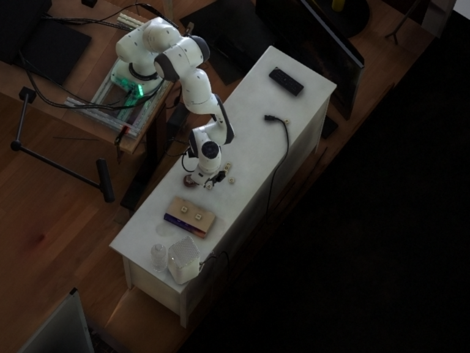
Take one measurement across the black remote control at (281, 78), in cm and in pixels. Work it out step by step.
Actual span: about 16.3 cm
Opposite edges: (271, 71), (300, 91)
Span in the image = sqrt((300 - 271)^2 + (91 - 71)^2) = 35 px
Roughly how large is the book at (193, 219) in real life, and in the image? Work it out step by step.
Actual span: about 19.4 cm
Opposite edges: (169, 207), (210, 227)
Span in the image = sqrt((210 - 169)^2 + (227 - 207)^2) = 46 px
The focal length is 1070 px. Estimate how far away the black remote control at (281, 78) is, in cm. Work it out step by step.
Depth = focal length * actual span / span in the image = 1070 * 16.3 / 35 = 498.3 cm
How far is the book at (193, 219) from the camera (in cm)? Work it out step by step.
Depth = focal length * actual span / span in the image = 1070 * 19.4 / 46 = 451.3 cm
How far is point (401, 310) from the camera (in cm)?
500.4
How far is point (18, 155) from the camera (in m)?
5.267
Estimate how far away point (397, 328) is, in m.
4.964
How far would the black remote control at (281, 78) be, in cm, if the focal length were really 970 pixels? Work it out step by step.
Depth = focal length * actual span / span in the image = 970 * 16.3 / 35 = 451.7 cm
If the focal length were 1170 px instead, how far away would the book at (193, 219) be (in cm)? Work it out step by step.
Depth = focal length * actual span / span in the image = 1170 * 19.4 / 46 = 493.4 cm
